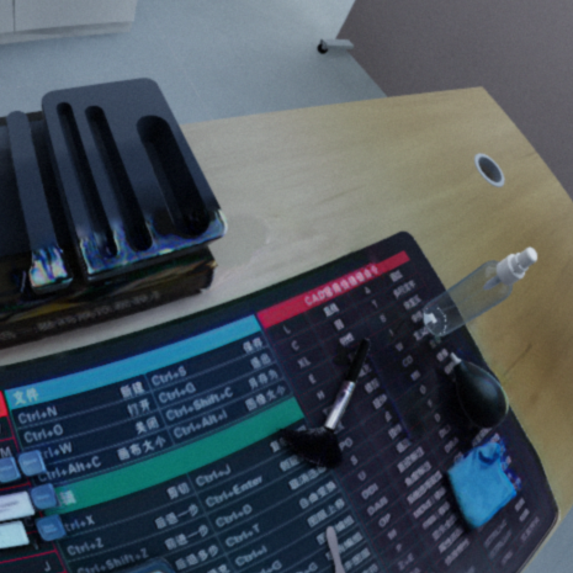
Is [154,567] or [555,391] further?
[555,391]

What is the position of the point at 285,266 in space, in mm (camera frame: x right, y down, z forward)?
(-1, -18, 404)

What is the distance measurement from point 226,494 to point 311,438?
0.077 meters

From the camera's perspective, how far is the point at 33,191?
24.8 cm

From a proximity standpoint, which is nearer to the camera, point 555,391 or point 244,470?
point 244,470

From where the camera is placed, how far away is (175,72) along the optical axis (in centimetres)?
149.3

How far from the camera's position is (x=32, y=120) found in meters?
0.307

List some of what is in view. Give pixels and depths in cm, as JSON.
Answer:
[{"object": "blue cloth", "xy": [462, 478], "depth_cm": 37.0}, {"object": "fan brush", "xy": [308, 444], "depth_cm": 33.4}, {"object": "tray", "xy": [84, 185], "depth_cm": 27.6}, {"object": "spray bottle", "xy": [472, 291], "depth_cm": 37.5}]

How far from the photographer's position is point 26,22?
1168 mm

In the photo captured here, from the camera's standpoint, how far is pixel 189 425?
31.1 cm

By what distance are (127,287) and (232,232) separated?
13.1cm

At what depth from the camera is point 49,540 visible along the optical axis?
9.05 inches

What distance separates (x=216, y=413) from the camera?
0.323 metres

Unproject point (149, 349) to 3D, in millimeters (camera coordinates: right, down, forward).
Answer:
(-100, 51, 321)

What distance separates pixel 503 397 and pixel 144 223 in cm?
35.4

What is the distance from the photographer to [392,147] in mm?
548

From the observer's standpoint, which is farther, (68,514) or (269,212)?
(269,212)

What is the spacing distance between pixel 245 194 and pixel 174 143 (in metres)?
0.117
